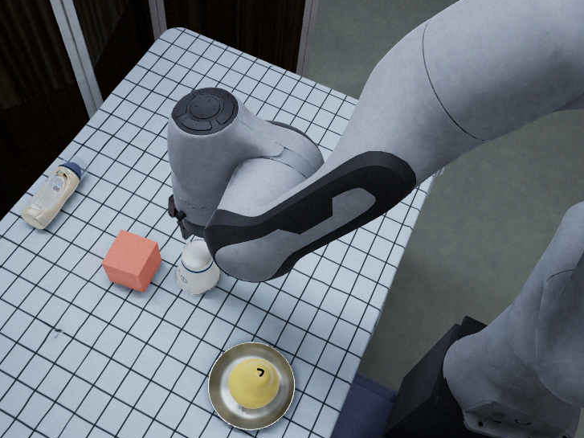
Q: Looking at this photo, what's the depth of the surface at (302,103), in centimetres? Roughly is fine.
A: 121 centimeters from the camera.
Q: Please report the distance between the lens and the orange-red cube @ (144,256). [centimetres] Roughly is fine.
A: It's roughly 92 centimeters from the lens.
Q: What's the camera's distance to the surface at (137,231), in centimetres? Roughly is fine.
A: The camera is 102 centimeters from the surface at (137,231).
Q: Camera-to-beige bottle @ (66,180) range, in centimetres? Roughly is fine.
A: Estimated at 101 centimeters.
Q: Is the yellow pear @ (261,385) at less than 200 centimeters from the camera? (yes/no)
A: yes
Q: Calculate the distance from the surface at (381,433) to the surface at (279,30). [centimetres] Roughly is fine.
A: It comes to 132 centimeters.
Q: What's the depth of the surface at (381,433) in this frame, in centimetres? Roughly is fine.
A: The surface at (381,433) sits about 123 centimeters away.
